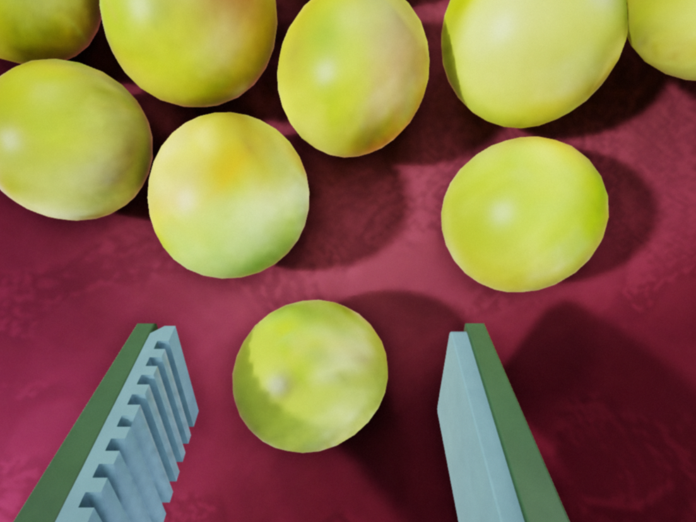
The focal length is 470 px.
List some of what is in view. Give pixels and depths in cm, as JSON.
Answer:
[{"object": "round yellow-green fruit", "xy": [317, 373], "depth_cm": 8.5}]

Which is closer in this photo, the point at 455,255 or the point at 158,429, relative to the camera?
the point at 158,429

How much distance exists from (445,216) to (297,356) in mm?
42

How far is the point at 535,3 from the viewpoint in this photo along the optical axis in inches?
3.29

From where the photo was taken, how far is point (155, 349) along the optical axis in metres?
0.082

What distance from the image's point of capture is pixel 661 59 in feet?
0.288

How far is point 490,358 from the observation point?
8.0 cm

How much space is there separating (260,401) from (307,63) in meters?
0.062

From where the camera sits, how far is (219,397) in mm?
116

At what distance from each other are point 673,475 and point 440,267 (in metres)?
0.066

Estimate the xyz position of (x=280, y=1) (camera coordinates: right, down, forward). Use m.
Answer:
(-0.016, -0.062, 0.114)

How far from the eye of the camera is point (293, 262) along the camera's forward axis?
0.387 ft

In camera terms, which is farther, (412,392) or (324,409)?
(412,392)

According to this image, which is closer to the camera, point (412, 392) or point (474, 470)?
point (474, 470)

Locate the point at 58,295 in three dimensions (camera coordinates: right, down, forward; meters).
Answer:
(-0.066, 0.008, 0.109)

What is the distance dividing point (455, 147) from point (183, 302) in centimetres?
7.7

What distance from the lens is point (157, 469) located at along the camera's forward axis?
0.078 metres

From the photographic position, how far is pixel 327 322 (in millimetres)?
91
